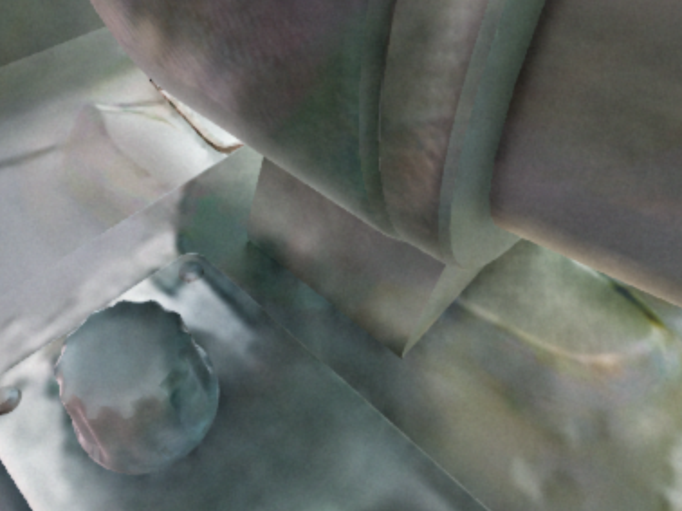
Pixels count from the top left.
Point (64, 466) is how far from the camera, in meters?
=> ~0.097 meters.
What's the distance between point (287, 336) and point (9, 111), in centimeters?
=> ~25.1 centimeters.
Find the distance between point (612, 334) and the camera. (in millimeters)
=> ~140 millimeters.
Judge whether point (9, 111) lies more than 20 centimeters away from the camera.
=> Yes.
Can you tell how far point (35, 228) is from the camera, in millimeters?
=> ~227 millimeters.
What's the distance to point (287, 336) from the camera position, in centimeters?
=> ~11.6 centimeters.
